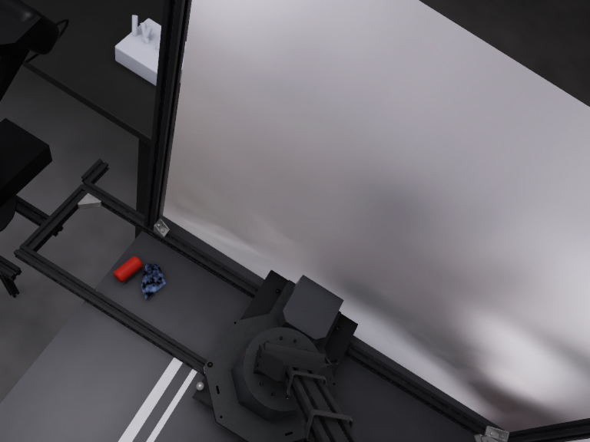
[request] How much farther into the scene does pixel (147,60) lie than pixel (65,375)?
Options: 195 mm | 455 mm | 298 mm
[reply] 298 mm
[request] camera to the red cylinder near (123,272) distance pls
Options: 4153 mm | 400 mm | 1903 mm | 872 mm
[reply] 872 mm
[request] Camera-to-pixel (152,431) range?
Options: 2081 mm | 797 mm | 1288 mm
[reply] 797 mm
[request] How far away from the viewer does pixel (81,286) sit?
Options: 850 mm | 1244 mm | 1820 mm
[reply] 850 mm
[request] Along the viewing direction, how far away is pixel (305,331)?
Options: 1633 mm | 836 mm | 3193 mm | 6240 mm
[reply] 836 mm
